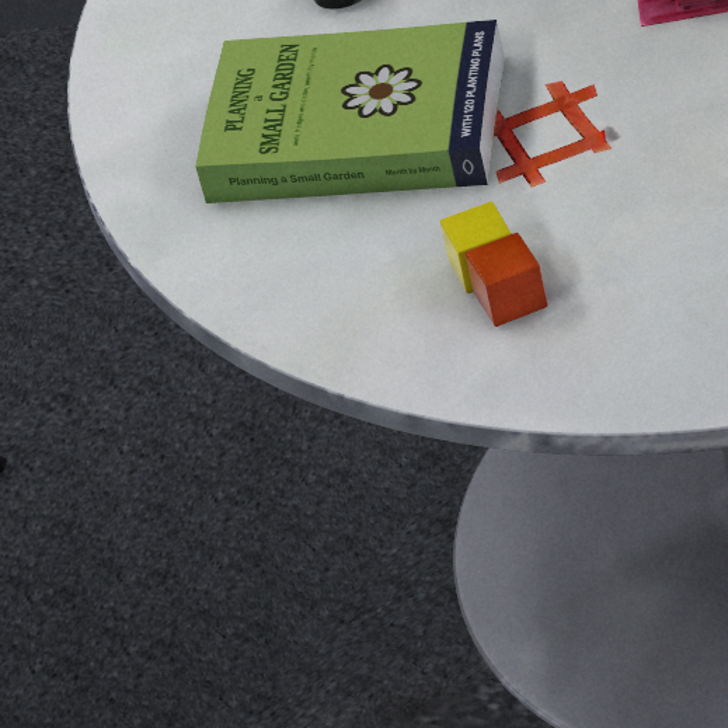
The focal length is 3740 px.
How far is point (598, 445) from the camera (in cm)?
304.6
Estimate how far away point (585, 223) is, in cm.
323.9
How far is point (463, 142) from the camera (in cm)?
327.8
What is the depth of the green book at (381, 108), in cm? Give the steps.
Physical size ≈ 26.3 cm
Edges: (204, 121), (497, 101)
Apparent size = √((497 - 204)² + (121 - 101)²) = 294 px
Distance = focal length × physical size / apparent size = 3740 × 26.3 / 294 = 334.6 cm
